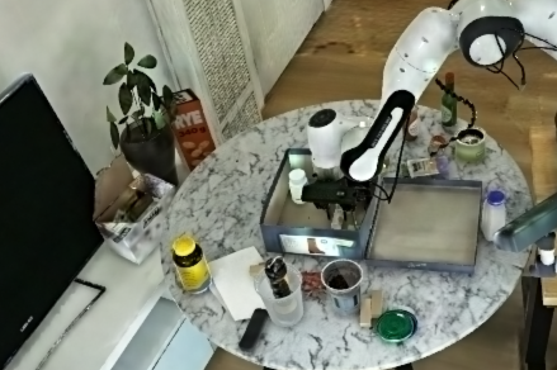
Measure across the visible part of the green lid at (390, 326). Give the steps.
True span: about 8.9 cm
Edges: (375, 326), (413, 326)
Span in pixels = 413 - 375 = 38 px
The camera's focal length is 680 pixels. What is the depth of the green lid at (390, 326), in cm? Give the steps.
Depth = focal length * true span / span in pixels = 680 * 8.9 / 38 = 159.3 cm
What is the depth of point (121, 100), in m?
2.059
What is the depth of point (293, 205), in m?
1.993
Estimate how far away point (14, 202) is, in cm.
187.2
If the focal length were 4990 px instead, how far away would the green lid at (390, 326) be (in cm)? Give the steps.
Depth = focal length * true span / span in pixels = 4990 * 8.9 / 38 = 1168.7 cm
